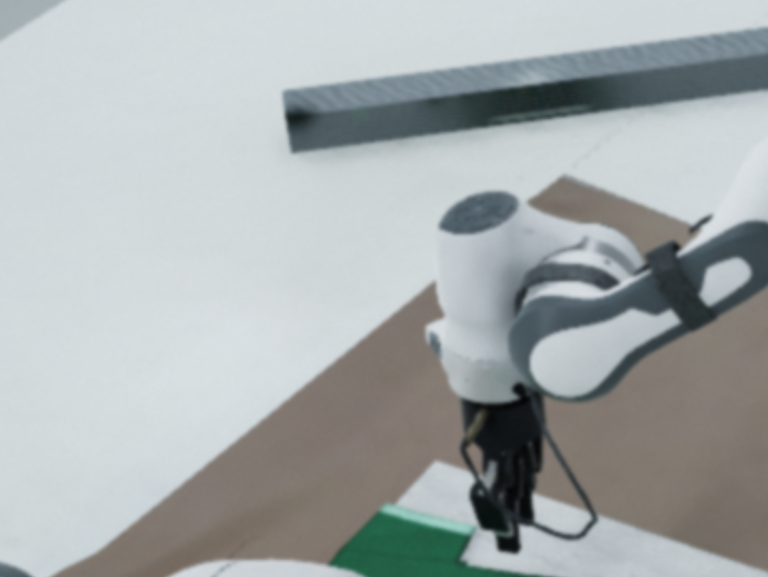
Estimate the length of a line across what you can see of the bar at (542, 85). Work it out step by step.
Actual span ≈ 7.5 cm
Endpoints: (539, 57), (547, 119)
Span in pixels = sqrt((547 - 539)^2 + (119 - 57)^2) = 63 px
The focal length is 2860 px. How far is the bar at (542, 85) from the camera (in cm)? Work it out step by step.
Distance from the camera = focal length * actual span / span in pixels = 2860 * 7.5 / 63 = 340.5 cm
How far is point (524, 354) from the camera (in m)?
2.390
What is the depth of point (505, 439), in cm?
255.2
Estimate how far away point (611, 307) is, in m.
2.368
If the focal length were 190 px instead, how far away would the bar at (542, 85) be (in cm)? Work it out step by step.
Distance from the camera = focal length * actual span / span in pixels = 190 * 7.5 / 63 = 22.6 cm
